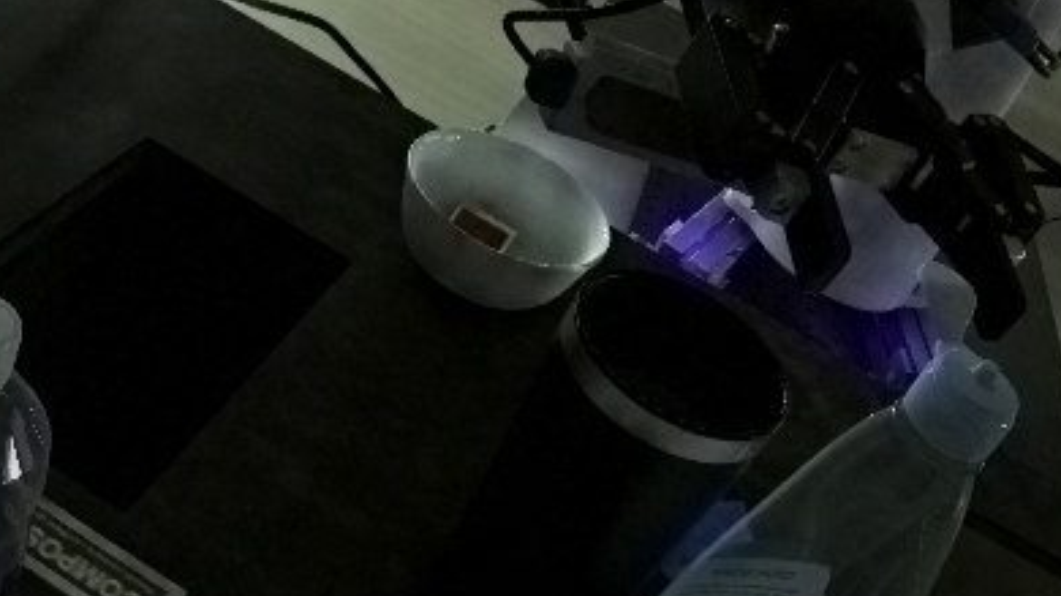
[request] Between the white bowl @ x=469, y=156 and the black cup @ x=686, y=404, which is further from where the shot was taken? Answer in JSON.
[reply] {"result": "white bowl"}
[request] Edge to edge, how wide is the white bowl @ x=469, y=156 (inches)? Answer in JSON.
[reply] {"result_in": 4.2}
[request] Distance of the black cup @ x=686, y=404 relative to the white bowl @ x=469, y=156 (inches)? Answer in JSON.
[reply] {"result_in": 11.5}
